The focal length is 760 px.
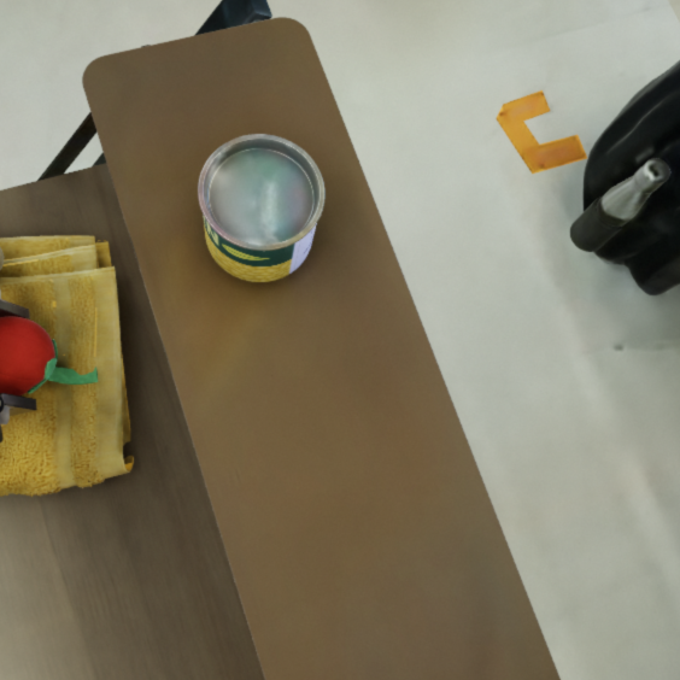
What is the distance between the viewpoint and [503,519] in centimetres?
126.7

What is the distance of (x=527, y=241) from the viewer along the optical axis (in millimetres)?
1392

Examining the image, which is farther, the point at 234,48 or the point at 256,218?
the point at 234,48

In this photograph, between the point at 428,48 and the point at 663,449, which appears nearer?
the point at 663,449

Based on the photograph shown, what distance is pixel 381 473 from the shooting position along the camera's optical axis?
0.425 meters

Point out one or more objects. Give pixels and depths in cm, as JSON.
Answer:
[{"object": "corn can", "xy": [276, 221], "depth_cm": 40.2}, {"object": "red tomato plush", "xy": [6, 369], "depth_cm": 47.3}]

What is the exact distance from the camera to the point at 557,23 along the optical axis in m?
1.515

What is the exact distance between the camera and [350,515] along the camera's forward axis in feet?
1.368

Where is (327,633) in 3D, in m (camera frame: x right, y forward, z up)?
(-0.007, 0.401, -0.153)

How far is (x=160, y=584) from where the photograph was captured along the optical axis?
0.517 meters

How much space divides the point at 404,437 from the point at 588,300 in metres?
1.042

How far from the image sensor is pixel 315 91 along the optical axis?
0.479m

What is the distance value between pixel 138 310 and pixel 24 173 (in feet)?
2.910

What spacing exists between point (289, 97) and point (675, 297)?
44.60 inches

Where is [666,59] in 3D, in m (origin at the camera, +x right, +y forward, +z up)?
(0.657, 1.525, 0.565)

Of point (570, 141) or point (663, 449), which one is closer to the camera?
point (663, 449)

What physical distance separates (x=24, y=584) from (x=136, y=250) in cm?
24.2

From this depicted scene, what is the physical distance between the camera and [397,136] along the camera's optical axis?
1.411 meters
